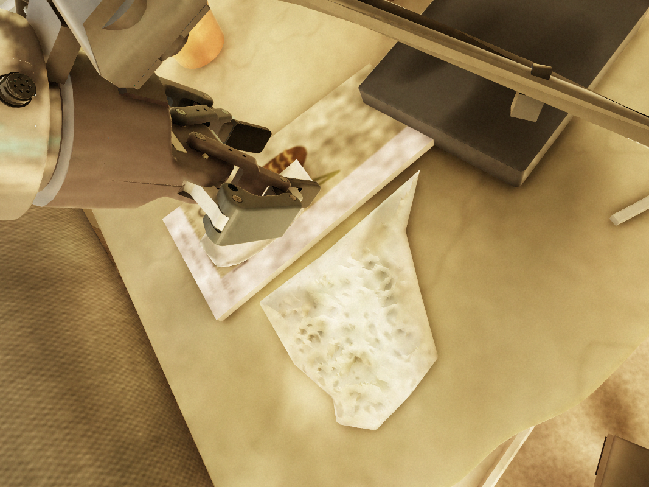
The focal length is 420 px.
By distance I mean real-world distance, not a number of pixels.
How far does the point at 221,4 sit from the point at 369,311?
39.8cm

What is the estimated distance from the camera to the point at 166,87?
0.283 meters

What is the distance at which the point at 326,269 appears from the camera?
0.311m

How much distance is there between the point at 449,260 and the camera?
316 mm

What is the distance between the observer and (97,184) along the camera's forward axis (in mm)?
194

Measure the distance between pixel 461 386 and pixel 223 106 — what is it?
0.343 metres

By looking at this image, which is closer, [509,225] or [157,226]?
[509,225]

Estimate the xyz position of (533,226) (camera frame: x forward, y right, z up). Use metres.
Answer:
(0.305, 0.155, 0.013)

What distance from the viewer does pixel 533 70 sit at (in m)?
0.074

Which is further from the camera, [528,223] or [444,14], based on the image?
[444,14]

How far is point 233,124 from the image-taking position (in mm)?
310

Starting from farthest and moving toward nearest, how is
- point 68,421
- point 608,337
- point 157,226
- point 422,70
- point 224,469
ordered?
point 157,226 → point 422,70 → point 224,469 → point 68,421 → point 608,337

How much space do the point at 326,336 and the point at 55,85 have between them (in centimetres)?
21.9

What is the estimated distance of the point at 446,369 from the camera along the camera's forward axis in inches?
11.55

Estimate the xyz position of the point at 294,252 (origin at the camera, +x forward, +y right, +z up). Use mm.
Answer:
(346, -24, -7)

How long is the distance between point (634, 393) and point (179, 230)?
822 mm

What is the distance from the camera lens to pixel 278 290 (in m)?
0.346
